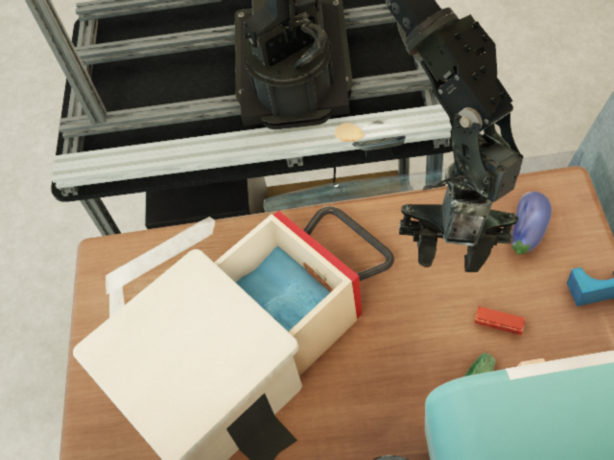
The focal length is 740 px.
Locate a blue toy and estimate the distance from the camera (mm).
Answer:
(602, 289), 729 mm

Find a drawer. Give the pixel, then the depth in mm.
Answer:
(324,264), 712 mm

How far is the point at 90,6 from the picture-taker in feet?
3.59

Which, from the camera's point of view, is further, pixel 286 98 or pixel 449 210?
pixel 286 98

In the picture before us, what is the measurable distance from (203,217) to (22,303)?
71.5 cm

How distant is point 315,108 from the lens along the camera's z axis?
0.90 meters

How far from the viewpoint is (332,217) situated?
84.4 cm

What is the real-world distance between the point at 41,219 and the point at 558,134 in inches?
48.14

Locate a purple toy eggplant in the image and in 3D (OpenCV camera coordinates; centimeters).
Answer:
(528, 238), at (23.0, 0.8, 76.7)

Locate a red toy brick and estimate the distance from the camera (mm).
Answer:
(490, 320), 741 mm

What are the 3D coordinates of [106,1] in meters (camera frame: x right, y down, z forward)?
(-0.296, -0.337, 1.088)

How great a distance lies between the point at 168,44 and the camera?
3.366ft

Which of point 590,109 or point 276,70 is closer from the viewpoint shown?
point 276,70

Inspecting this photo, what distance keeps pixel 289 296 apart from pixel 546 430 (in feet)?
0.98

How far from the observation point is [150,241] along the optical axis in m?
0.85

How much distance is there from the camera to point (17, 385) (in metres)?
1.51

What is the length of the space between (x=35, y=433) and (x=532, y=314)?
1.08 meters

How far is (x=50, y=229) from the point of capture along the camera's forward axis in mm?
1719

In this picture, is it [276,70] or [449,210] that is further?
[276,70]

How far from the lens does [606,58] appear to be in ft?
5.95

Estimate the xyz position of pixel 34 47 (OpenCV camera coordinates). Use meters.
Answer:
(-0.766, -0.513, 2.071)
